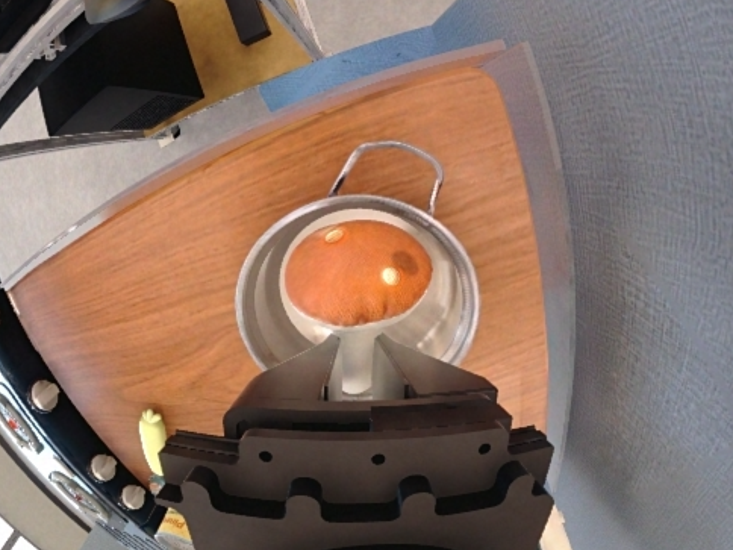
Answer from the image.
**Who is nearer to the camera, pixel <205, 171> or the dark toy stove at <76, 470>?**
It's pixel <205, 171>.

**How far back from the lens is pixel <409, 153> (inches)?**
5 inches, roughly.

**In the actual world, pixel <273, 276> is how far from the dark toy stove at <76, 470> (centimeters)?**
About 30 centimeters.

